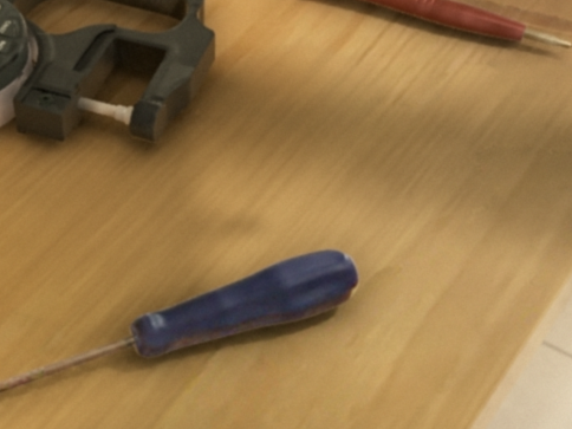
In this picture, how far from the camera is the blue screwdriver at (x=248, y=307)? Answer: ~35.2 cm.
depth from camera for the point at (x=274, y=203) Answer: ~40.3 cm.
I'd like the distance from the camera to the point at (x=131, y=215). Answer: ~39.5 cm.
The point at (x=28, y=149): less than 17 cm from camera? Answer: No.
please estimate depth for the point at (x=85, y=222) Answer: ~39.1 cm.
